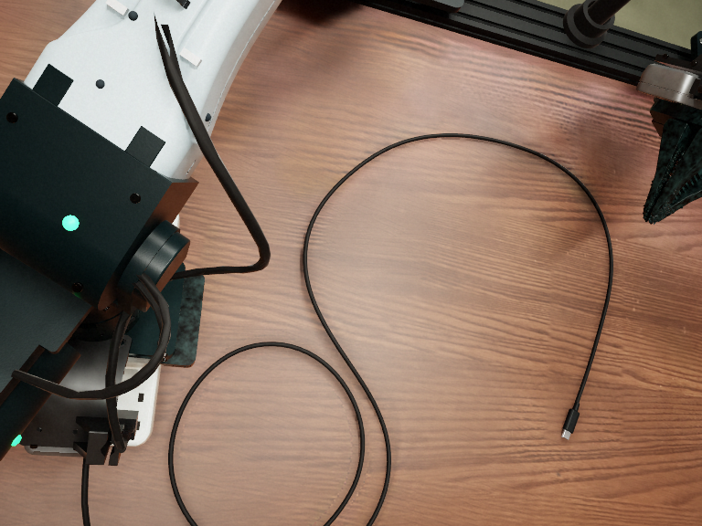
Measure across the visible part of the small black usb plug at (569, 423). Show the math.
Physical size ≈ 3.9 cm
Opposite edges: (564, 438), (577, 402)
Size in the image = √((577 − 564)² + (438 − 402)²) = 38 px
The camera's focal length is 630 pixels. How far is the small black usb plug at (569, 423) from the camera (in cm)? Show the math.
Distance = focal length × physical size / size in the image = 630 × 3.9 / 38 = 64.7 cm
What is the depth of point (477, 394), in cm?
62.3
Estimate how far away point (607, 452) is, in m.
0.65
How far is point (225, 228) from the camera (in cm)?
59.1
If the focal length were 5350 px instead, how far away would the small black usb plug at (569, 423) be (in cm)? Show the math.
Distance = focal length × physical size / size in the image = 5350 × 3.9 / 38 = 549.1 cm
